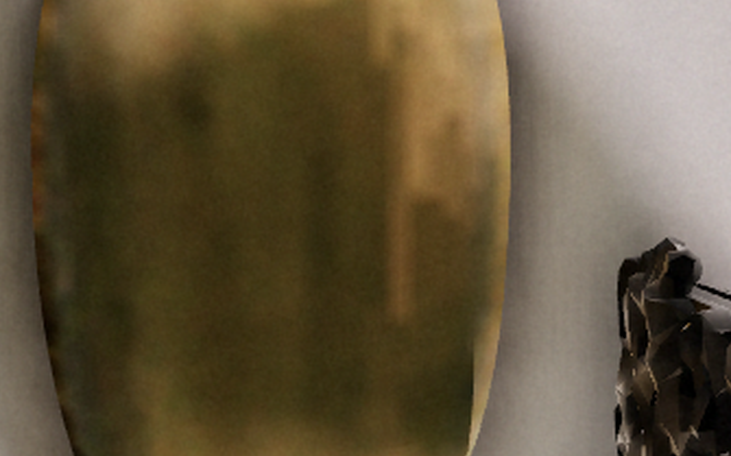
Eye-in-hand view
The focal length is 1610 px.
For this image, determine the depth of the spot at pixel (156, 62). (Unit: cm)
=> 8.8 cm
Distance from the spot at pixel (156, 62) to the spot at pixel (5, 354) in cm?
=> 2.8 cm
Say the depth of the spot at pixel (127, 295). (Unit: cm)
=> 9.4 cm
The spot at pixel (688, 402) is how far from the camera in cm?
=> 8.0 cm
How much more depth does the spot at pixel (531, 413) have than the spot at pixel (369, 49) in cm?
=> 2.1 cm
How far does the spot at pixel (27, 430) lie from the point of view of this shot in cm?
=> 10.8 cm
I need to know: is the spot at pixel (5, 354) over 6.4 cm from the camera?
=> yes
